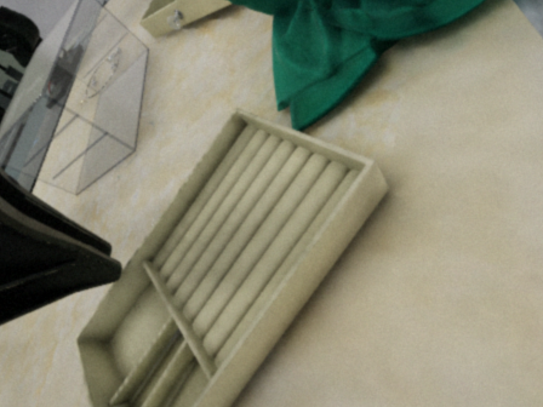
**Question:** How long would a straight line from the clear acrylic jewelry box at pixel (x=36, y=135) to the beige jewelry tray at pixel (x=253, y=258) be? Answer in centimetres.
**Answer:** 32.3

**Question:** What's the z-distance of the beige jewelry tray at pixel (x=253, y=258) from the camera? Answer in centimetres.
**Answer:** 18.2

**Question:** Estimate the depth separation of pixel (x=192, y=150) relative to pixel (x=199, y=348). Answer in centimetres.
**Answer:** 13.8

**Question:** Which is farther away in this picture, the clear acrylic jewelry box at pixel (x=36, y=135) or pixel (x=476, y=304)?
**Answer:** clear acrylic jewelry box at pixel (x=36, y=135)

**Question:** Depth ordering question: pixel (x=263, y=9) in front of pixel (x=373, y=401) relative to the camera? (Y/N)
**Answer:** N.

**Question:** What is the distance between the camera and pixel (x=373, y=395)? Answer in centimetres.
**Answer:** 12.9

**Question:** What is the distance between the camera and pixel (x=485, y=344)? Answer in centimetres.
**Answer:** 11.5

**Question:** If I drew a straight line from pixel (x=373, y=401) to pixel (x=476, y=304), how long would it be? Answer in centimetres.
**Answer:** 6.3

